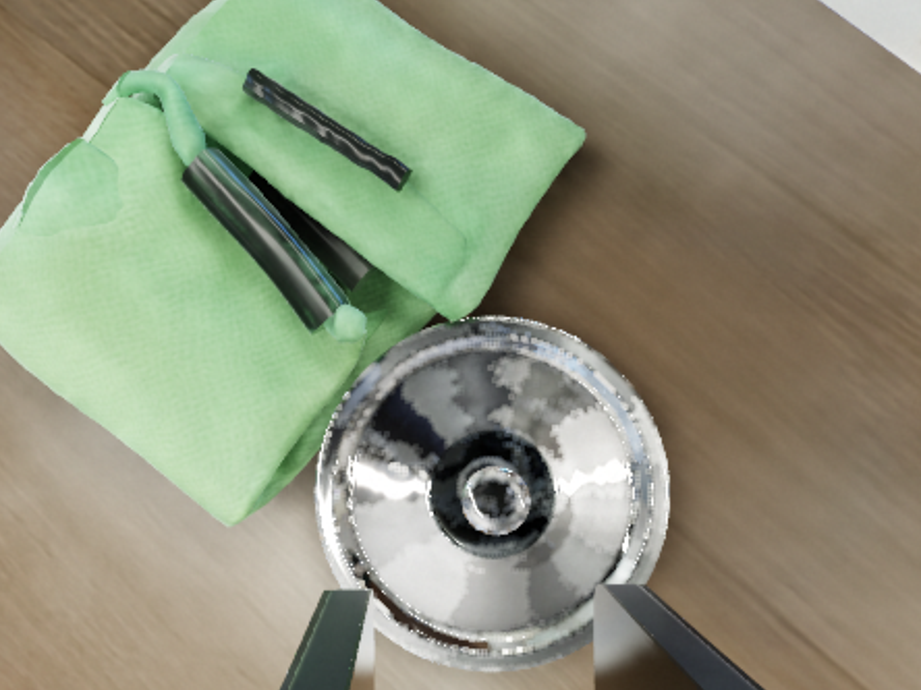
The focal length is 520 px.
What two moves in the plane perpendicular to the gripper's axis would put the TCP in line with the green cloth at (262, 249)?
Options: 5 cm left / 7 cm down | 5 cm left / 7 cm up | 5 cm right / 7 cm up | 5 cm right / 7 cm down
5 cm left / 7 cm up
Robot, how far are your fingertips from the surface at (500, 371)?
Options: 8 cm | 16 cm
8 cm
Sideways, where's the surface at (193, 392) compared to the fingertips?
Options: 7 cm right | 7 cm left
7 cm left
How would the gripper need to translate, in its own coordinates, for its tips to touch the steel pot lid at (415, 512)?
1 cm left / 1 cm up / 6 cm forward
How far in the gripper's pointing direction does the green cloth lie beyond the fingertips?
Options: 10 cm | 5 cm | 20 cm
5 cm
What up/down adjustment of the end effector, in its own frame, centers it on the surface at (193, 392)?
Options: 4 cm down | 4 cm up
4 cm up
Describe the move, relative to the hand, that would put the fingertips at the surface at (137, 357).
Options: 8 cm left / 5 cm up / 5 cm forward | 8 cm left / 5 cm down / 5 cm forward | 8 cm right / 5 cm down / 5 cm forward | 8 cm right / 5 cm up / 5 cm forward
8 cm left / 5 cm up / 5 cm forward
